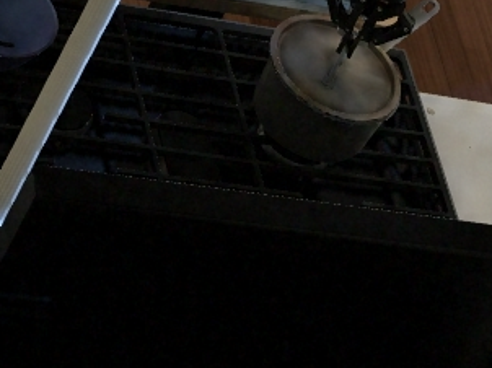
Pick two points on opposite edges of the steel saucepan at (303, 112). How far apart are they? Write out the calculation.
True size ≈ 16.8 cm
Edge pixels: (254, 97), (372, 133)
Size in the image = √((372 - 254)² + (133 - 97)²) = 123 px
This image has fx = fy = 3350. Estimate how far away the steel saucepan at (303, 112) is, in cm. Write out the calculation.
Depth = focal length · true size / size in the image = 3350 · 16.8 / 123 = 457.6 cm
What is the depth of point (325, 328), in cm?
420.7
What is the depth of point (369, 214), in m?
4.116
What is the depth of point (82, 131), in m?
4.431
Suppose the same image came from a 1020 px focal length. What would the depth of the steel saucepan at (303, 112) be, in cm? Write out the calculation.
Depth = focal length · true size / size in the image = 1020 · 16.8 / 123 = 139.3 cm
